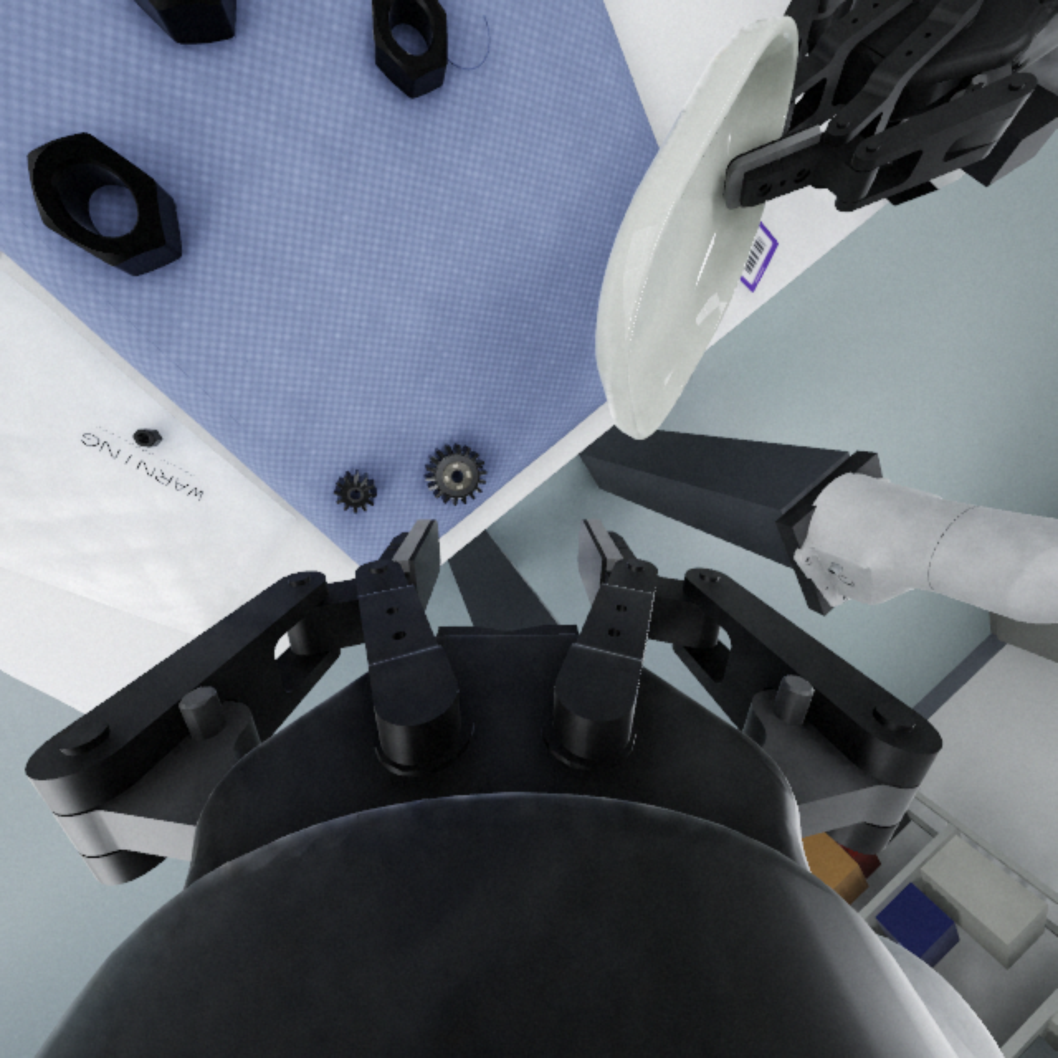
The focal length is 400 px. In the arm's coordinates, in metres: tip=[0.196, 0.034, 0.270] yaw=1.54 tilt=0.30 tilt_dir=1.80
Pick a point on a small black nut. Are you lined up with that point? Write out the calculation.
Small black nut: pixel (399, 65)
Spot straight below the gripper: (442, 467)
Offset right in the picture: about -0.012 m
Offset up in the picture: about 0.253 m
Picture right, in the arm's axes = (cos(yaw), sin(yaw)) = (cos(1.54), sin(1.54)) = (0.031, 1.000)
Picture up, in the arm's axes = (-sin(yaw), cos(yaw)) = (-1.000, 0.031)
Move = offset right * picture right + offset up * picture up = -0.012 * (0.031, 1.000) + 0.253 * (-1.000, 0.031) = (-0.253, -0.004) m
Goal = tip + move = (0.196, 0.034) + (-0.253, -0.004) = (-0.057, 0.030) m
Length of the move = sqrt((-0.253)^2 + (-0.004)^2) = 0.253 m
Lined up (within 0.02 m)? 0.253 >= 0.02, so no
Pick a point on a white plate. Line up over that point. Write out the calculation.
White plate: pixel (686, 217)
Spot straight below the gripper: (442, 467)
Offset right in the picture: about 0.108 m
Offset up in the picture: about 0.139 m
Picture right, in the arm's axes = (cos(yaw), sin(yaw)) = (cos(1.54), sin(1.54)) = (0.031, 1.000)
Picture up, in the arm's axes = (-sin(yaw), cos(yaw)) = (-1.000, 0.031)
Move = offset right * picture right + offset up * picture up = 0.108 * (0.031, 1.000) + 0.139 * (-1.000, 0.031) = (-0.136, 0.112) m
Goal = tip + move = (0.196, 0.034) + (-0.136, 0.112) = (0.060, 0.146) m
Length of the move = sqrt((-0.136)^2 + 0.112^2) = 0.176 m
Lined up already (within 0.02 m)? 0.176 >= 0.02, so no
